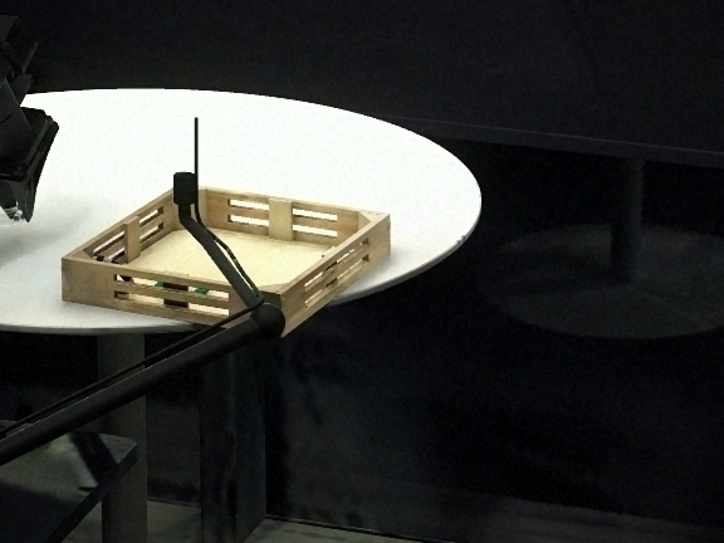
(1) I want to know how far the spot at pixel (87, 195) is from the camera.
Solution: 14.1 feet
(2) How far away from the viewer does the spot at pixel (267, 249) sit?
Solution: 13.5 feet
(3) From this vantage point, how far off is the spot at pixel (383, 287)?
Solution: 13.2 feet
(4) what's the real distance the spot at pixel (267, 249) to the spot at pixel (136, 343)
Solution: 1.0 feet
